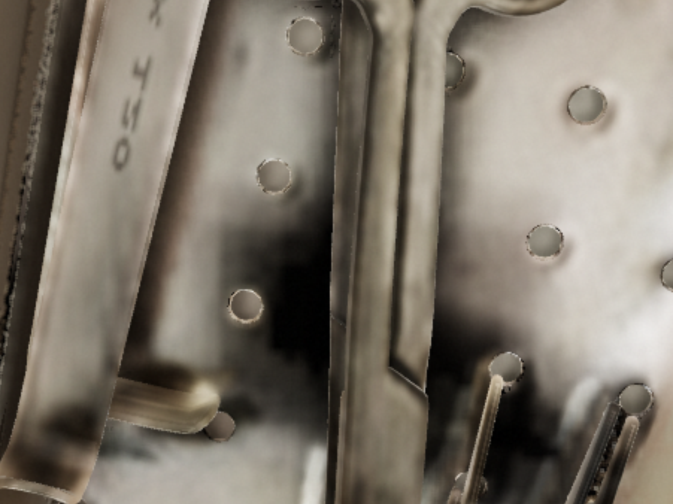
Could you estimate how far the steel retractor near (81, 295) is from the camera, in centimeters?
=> 12 cm.
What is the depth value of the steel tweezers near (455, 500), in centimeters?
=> 13 cm.
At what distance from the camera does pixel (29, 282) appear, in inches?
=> 5 in.
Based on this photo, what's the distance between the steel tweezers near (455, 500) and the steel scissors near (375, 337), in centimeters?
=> 3 cm.
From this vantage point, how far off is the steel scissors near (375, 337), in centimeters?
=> 11 cm.
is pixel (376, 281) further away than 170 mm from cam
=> No.
